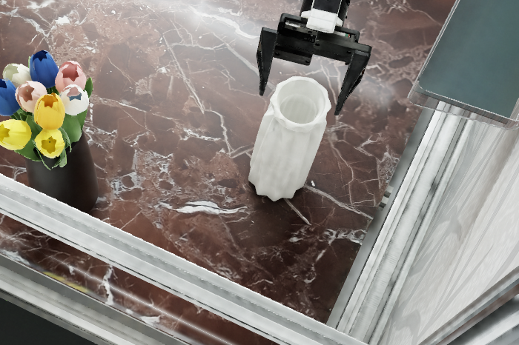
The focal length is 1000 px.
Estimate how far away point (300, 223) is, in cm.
141.4
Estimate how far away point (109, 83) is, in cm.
148.5
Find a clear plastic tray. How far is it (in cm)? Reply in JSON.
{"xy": [494, 119], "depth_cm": 107.0}
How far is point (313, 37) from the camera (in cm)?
127.1
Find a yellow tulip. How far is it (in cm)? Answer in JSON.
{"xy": [55, 148], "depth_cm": 115.3}
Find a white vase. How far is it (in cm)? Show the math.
Location: (297, 139)
Endpoints: (259, 127), (318, 148)
Size in the image = sqrt((318 - 259)^2 + (148 - 127)^2) = 63 px
Real size: about 7.9 cm
Distance = focal length * real size / size in the image = 1000 * 7.9 / 63 = 125.4 cm
